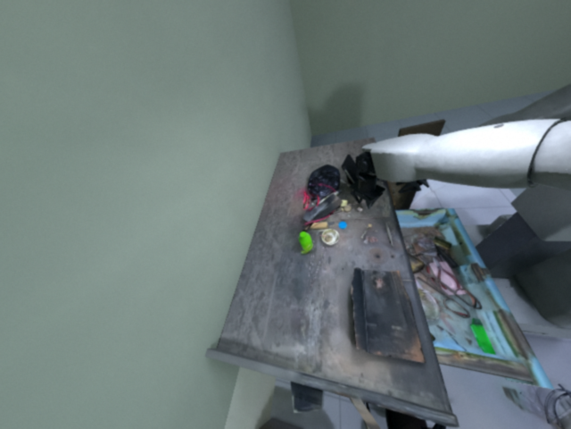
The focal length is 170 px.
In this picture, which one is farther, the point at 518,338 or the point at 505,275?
the point at 505,275

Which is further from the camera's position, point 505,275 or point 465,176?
point 505,275

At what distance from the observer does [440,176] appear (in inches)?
13.31

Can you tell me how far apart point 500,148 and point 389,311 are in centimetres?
42.9

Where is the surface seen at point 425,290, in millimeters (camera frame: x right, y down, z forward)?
(454, 248, 542)

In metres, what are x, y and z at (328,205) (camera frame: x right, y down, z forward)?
(0.192, -0.041, 0.739)

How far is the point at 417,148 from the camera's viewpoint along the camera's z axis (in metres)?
0.36

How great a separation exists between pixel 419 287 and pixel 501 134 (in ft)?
1.63

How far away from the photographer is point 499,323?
0.44m

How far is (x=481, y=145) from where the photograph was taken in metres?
0.27

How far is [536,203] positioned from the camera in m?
0.54

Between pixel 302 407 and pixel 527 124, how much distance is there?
2.325ft

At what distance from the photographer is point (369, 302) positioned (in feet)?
1.61

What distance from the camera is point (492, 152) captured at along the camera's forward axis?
25.9 centimetres

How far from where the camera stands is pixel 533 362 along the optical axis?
1.260ft

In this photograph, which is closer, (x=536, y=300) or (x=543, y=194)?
(x=543, y=194)

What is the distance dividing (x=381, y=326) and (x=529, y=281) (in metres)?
0.86
